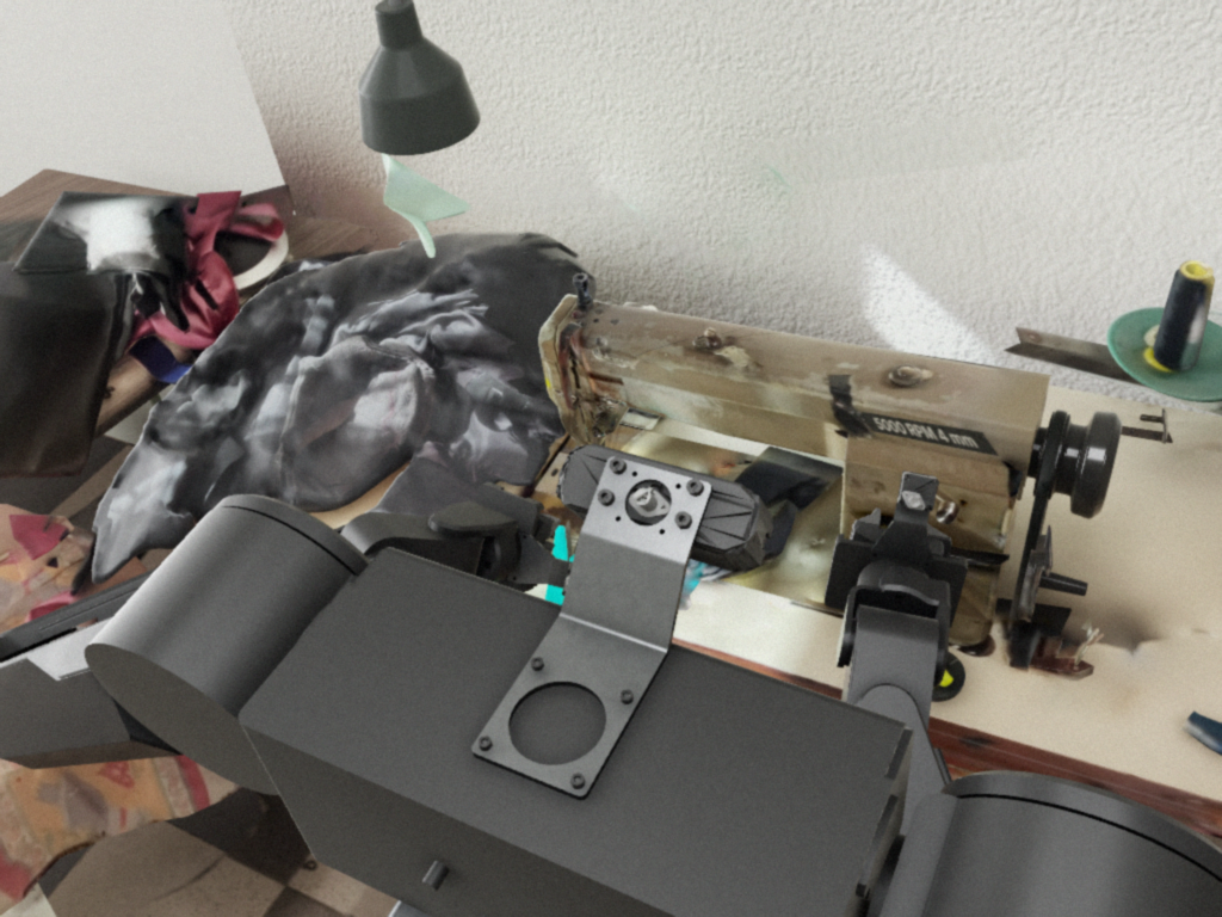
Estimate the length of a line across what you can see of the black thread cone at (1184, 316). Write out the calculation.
True span ≈ 11.2 cm
Opposite edges: (1172, 368), (1198, 261)
Apparent span = √((1198 - 1172)² + (368 - 261)²) = 110 px
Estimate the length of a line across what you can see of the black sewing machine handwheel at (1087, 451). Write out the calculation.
True span ≈ 8.7 cm
Opposite edges: (1072, 513), (1097, 410)
Apparent span = √((1097 - 1072)² + (513 - 410)²) = 106 px
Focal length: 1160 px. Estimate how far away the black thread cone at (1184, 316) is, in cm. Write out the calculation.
Depth = focal length × true span / apparent span = 1160 × 11.2 / 110 = 118.1 cm
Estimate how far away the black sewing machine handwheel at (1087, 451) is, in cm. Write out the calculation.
Depth = focal length × true span / apparent span = 1160 × 8.7 / 106 = 95.2 cm
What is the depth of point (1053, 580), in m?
1.02
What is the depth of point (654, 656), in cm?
48.9
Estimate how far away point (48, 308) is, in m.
1.48
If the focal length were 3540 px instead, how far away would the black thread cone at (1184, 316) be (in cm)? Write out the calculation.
Depth = focal length × true span / apparent span = 3540 × 11.2 / 110 = 360.4 cm
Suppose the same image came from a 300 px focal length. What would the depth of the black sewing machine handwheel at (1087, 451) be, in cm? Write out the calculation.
Depth = focal length × true span / apparent span = 300 × 8.7 / 106 = 24.6 cm
